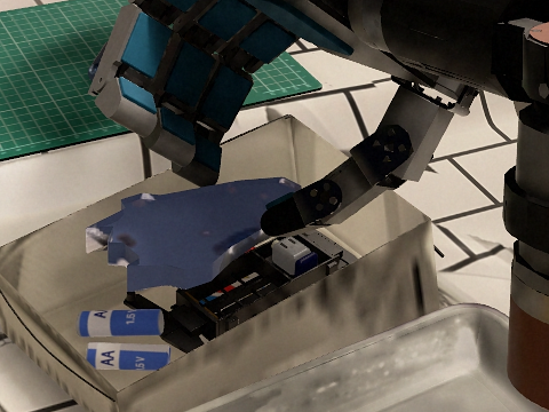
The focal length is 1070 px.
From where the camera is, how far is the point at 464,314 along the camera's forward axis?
1.973 feet

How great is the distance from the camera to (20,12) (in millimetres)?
883

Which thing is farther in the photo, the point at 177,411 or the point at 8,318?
the point at 8,318

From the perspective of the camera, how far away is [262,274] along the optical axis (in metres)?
0.658

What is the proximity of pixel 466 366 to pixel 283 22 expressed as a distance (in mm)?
219

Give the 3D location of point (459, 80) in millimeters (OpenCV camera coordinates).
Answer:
(73, -50, 420)

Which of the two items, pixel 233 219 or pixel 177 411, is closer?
pixel 177 411

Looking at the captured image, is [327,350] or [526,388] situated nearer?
[526,388]

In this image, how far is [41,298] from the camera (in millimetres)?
630

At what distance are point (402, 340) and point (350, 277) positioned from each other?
4.6cm

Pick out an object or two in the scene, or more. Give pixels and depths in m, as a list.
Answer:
- blue car body shell (160, 239): 0.586 m
- blue battery (128, 324): 0.603 m

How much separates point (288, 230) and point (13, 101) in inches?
11.24

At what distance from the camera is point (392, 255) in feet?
2.027

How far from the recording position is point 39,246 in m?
0.629

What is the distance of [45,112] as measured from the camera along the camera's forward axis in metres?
0.752

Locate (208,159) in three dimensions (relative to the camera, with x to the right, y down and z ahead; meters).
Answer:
(-0.038, -0.027, 0.623)

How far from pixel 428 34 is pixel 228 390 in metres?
0.243

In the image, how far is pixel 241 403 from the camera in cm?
54.1
